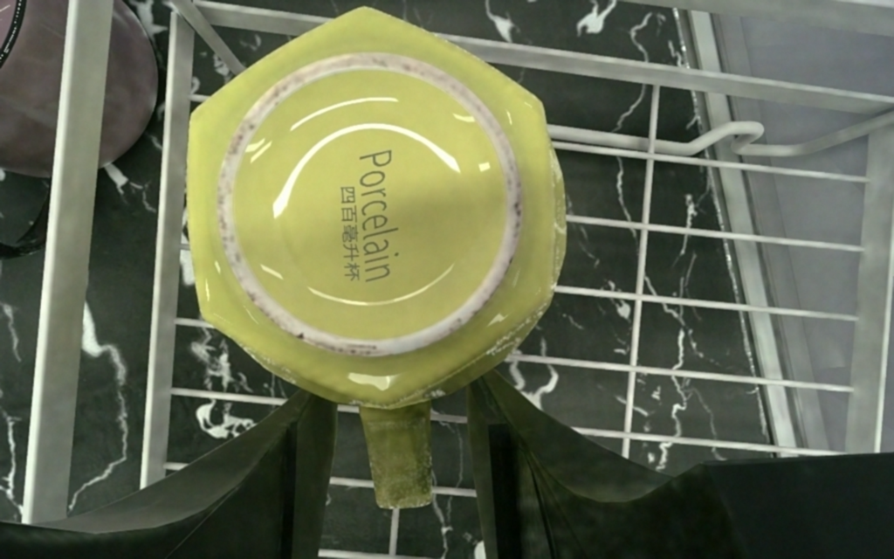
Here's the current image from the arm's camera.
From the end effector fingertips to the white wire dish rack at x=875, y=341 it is 0.176 m.
